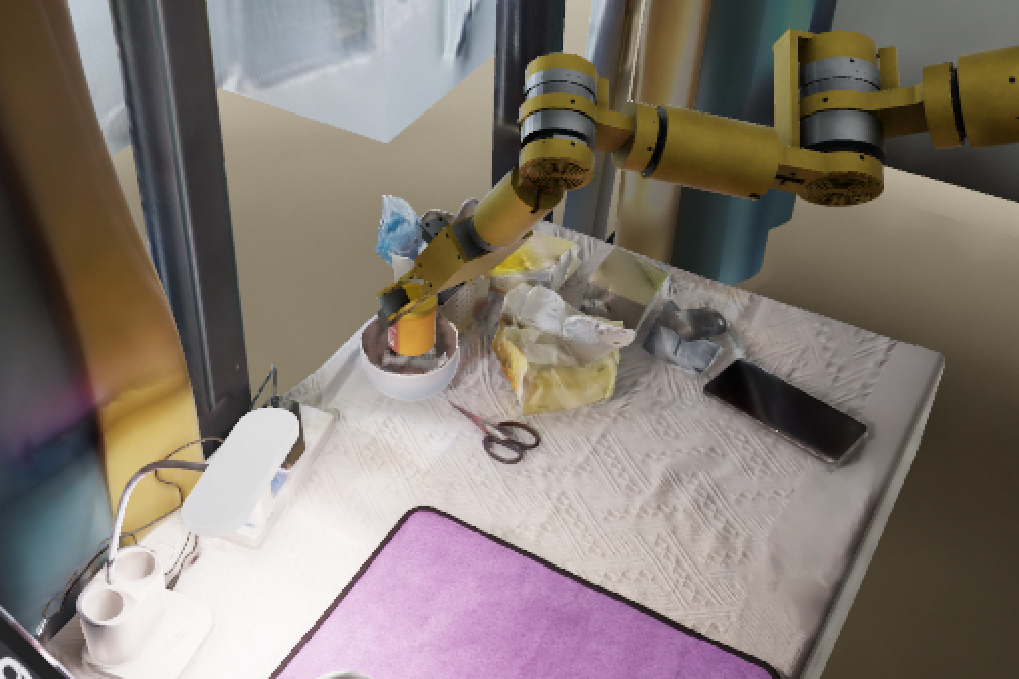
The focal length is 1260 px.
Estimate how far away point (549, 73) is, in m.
1.076
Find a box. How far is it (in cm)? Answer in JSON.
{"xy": [620, 272], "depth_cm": 151.0}
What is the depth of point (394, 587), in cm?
123.5
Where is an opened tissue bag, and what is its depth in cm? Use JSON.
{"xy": [527, 316], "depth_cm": 146.3}
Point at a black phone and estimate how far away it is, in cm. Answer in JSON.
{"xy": [752, 396], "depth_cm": 142.2}
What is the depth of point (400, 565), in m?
1.257
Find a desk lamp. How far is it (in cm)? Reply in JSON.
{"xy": [123, 593], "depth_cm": 115.4}
